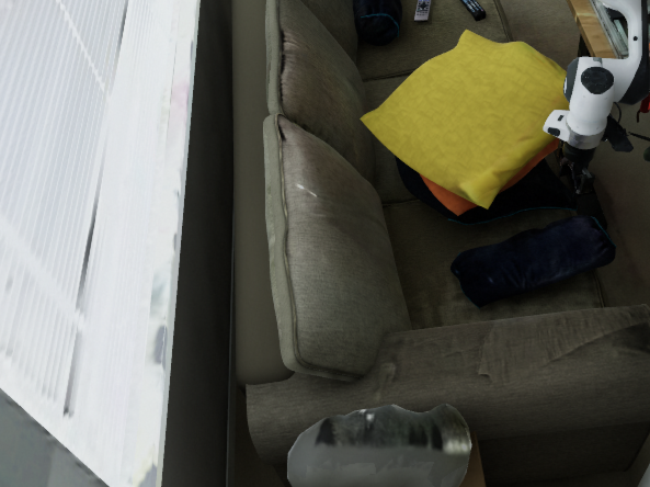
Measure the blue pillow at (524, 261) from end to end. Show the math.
Real size ≈ 39.6 cm
Endpoints: (460, 284), (608, 233)
Size in the image = √((608 − 460)² + (284 − 233)²) = 157 px
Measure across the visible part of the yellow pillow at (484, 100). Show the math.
Real size ≈ 44.0 cm
Endpoints: (416, 171), (534, 49)
Size in the image = √((534 − 416)² + (171 − 49)²) = 170 px
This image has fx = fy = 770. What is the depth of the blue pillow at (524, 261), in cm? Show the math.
Depth = focal length × real size ÷ size in the image = 770 × 39.6 ÷ 157 = 194.2 cm
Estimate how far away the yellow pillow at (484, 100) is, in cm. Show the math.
Depth = focal length × real size ÷ size in the image = 770 × 44.0 ÷ 170 = 199.3 cm
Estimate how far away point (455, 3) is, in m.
2.82
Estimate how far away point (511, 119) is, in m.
1.99
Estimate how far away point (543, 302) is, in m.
2.06
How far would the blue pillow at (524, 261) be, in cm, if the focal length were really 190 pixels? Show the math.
Depth = focal length × real size ÷ size in the image = 190 × 39.6 ÷ 157 = 47.9 cm
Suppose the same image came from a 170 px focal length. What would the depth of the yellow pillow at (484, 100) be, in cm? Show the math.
Depth = focal length × real size ÷ size in the image = 170 × 44.0 ÷ 170 = 44.0 cm
